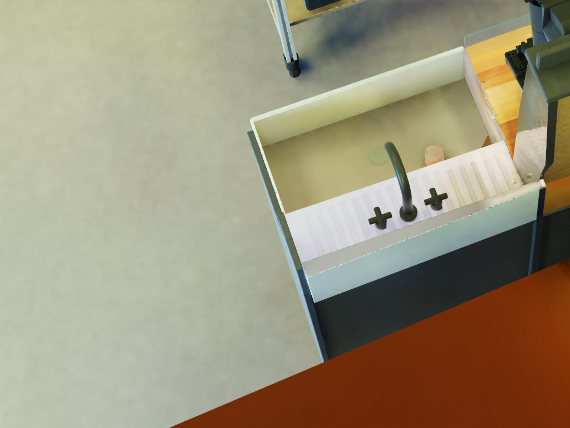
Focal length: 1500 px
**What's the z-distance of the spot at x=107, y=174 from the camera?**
~2.83 m

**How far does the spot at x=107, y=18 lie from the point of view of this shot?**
~2.96 m

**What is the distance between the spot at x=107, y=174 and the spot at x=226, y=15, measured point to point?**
~0.40 m

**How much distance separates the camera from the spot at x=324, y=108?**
~2.27 m

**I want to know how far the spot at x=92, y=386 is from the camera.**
~2.67 m

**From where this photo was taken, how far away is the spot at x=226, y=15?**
~2.94 m

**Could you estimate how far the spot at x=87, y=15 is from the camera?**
~2.97 m

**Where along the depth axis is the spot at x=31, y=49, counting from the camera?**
~2.96 m

